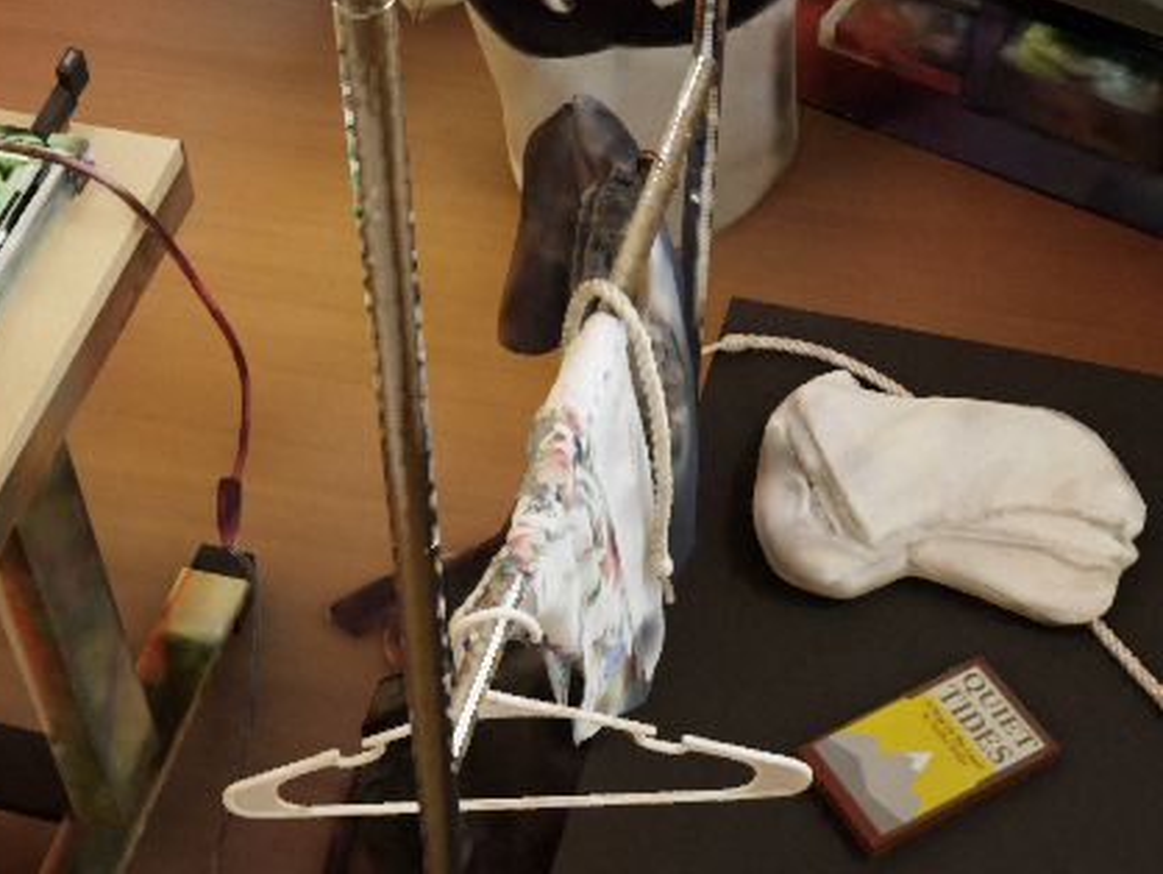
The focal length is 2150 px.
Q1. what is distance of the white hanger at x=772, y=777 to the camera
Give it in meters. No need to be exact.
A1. 1.5

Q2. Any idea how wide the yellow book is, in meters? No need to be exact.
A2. 0.1

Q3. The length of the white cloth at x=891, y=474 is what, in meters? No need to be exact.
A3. 0.3

